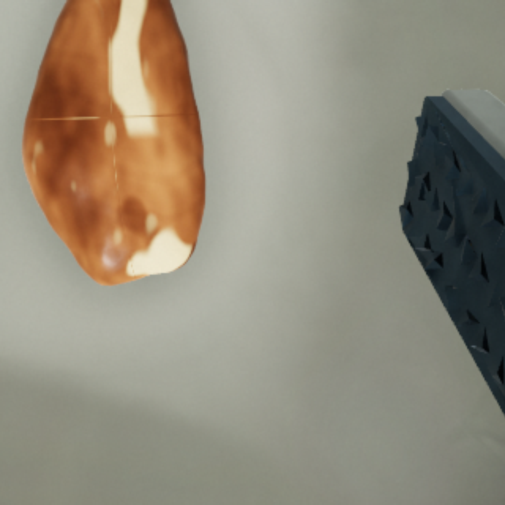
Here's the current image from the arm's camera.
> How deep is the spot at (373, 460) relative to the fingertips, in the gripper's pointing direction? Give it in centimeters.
2.1 centimeters
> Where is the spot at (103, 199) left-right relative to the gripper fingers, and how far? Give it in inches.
left 0.6 inches
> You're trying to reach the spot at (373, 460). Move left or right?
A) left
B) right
B
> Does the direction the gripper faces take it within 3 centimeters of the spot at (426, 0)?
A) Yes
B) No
B
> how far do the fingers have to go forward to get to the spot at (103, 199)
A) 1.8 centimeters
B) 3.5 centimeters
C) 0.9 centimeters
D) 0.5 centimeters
B
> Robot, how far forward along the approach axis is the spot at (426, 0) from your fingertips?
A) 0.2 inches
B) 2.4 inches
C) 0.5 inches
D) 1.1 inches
B
